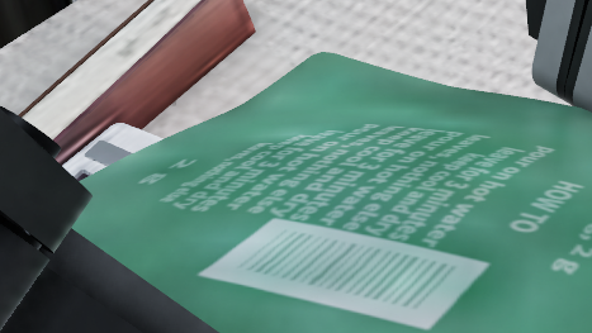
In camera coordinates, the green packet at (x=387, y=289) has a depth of 160 millimeters.
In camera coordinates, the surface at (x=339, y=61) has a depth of 235 millimeters.
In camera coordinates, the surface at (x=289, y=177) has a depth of 185 millimeters.
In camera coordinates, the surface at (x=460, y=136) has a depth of 198 millimeters.
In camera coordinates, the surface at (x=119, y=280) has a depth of 127 millimeters.
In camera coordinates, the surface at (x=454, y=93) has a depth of 224 millimeters.
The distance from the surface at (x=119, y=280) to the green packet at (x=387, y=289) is 41 millimeters.
